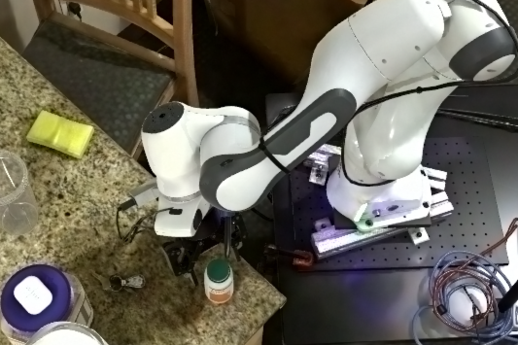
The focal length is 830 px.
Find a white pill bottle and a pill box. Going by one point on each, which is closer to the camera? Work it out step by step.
White pill bottle: at (214, 293), depth ~ 146.4 cm
Pill box: at (39, 293), depth ~ 131.7 cm
Comparison: 131.7 < 146.4
Closer to the camera: pill box
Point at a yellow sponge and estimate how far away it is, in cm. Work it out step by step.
Location: (52, 124)
Edges: (33, 124), (88, 143)
Size in the image = sqrt((88 - 33)**2 + (143 - 124)**2) = 58 px
Actual size ~ 12.0 cm
Distance from the camera = focal length * actual size / size in the image = 830 * 12.0 / 58 = 171.7 cm
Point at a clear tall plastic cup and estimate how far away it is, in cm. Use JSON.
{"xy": [16, 209], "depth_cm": 146.6}
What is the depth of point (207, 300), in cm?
151.1
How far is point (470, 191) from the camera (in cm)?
185.8
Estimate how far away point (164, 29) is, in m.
2.118
